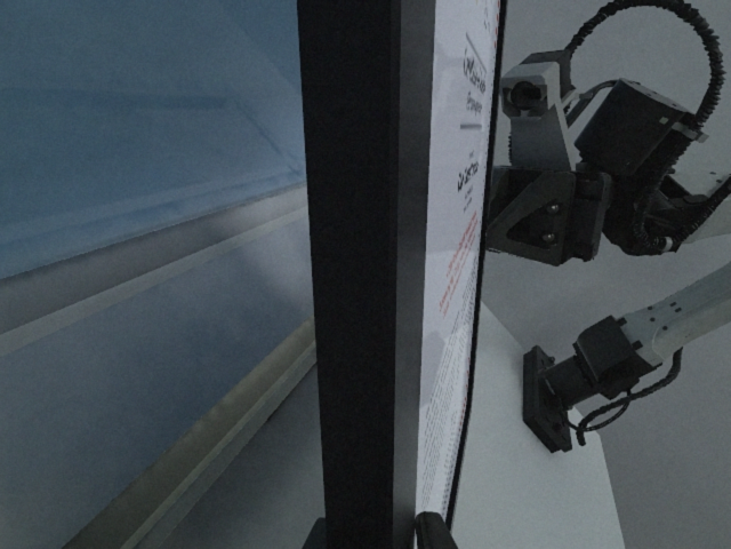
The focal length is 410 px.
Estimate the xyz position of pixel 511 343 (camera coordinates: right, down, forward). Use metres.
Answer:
(0.256, 0.121, 0.726)

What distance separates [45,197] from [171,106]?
0.241 feet

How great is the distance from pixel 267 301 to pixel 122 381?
0.457ft

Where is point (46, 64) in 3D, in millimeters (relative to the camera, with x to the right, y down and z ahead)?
(-109, -72, 142)

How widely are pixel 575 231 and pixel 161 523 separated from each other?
0.318 meters

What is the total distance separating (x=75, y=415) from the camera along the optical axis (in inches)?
8.46

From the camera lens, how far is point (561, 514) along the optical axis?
50.1cm

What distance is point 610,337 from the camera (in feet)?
1.846

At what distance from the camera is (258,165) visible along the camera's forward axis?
0.361m

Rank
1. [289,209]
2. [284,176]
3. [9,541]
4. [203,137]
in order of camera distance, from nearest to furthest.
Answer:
1. [9,541]
2. [203,137]
3. [284,176]
4. [289,209]

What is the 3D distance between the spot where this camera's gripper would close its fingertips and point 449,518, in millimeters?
163

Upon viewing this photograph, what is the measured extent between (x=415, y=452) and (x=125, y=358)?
0.762ft

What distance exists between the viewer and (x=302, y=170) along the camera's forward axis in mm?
474

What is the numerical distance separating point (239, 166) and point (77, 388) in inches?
7.56

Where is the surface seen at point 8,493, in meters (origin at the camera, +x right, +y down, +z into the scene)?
(-0.156, 0.095, 0.181)

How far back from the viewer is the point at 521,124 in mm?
311

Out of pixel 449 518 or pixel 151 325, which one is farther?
pixel 151 325

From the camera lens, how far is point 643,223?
1.215 feet

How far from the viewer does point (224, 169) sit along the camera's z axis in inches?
12.49

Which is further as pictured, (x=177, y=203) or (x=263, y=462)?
(x=177, y=203)

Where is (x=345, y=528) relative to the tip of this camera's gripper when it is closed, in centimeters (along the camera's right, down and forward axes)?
(-0.6, -1.6, -2.4)

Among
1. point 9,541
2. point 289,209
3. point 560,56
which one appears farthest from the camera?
point 289,209

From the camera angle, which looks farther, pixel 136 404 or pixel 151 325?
pixel 151 325

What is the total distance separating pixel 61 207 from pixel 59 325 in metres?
0.071

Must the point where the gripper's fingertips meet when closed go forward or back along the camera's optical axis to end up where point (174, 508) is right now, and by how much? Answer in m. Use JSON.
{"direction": "forward", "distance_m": 0.133}

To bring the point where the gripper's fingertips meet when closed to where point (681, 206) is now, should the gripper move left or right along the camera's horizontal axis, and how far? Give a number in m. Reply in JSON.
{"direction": "right", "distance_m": 0.281}

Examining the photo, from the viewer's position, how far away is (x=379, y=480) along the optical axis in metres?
0.060
